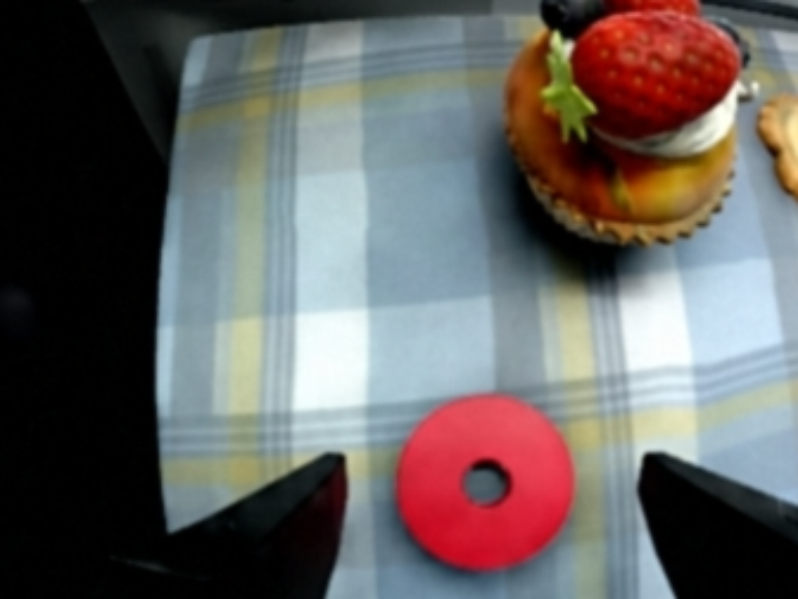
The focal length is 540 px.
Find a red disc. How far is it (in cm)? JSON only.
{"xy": [438, 476], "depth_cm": 12.5}
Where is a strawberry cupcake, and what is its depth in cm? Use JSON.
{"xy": [623, 124], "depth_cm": 9.2}
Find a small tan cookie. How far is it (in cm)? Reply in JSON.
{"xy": [782, 122], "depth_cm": 15.5}
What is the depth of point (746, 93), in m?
0.105
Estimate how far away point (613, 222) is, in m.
0.118
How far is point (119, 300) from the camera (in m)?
0.658
